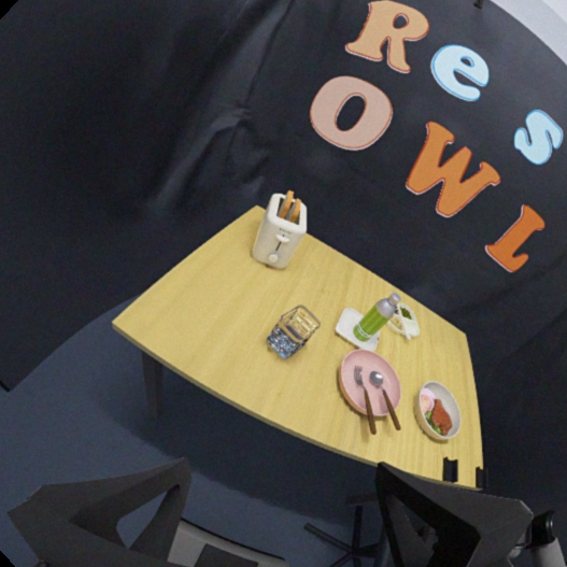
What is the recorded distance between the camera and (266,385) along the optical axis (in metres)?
0.580

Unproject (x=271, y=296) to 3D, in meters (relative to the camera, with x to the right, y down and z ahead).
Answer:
(-0.034, 0.037, 0.784)

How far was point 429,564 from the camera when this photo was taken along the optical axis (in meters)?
0.042

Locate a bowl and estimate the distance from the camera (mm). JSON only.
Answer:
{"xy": [438, 390], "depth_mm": 747}

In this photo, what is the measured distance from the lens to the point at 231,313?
2.247ft

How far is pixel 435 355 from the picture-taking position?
35.10 inches

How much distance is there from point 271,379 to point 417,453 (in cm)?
45.2

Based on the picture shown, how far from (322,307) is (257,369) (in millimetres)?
320

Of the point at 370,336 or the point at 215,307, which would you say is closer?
the point at 215,307

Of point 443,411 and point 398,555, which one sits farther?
point 443,411

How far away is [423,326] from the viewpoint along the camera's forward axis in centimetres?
99.1

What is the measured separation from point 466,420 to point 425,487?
96.0cm

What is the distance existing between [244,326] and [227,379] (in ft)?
0.508

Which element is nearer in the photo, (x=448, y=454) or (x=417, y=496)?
(x=417, y=496)

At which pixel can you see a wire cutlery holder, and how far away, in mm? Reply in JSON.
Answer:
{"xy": [270, 341], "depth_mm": 662}

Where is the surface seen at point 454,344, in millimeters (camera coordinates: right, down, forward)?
(733, 264, 997)

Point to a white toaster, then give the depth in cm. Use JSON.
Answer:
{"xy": [275, 244], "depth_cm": 81.3}

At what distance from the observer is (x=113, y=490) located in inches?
2.20

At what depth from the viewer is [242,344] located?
24.91 inches

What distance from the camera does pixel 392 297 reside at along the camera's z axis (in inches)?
27.24
